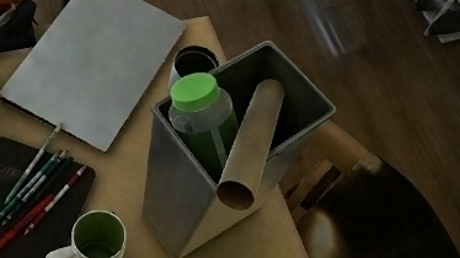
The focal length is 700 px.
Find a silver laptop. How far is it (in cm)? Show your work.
Location: (111, 50)
Edge pixels: (45, 31), (143, 93)
Size in the image = √((143 − 45)² + (93 − 31)²) = 116 px
Physical size ≈ 23.0 cm
Depth = focal length × physical size / size in the image = 700 × 23.0 / 116 = 138.8 cm
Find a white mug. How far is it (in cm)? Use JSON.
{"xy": [102, 256], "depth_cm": 119.4}
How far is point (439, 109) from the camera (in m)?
2.40
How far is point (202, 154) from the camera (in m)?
0.92
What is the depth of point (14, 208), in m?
1.21
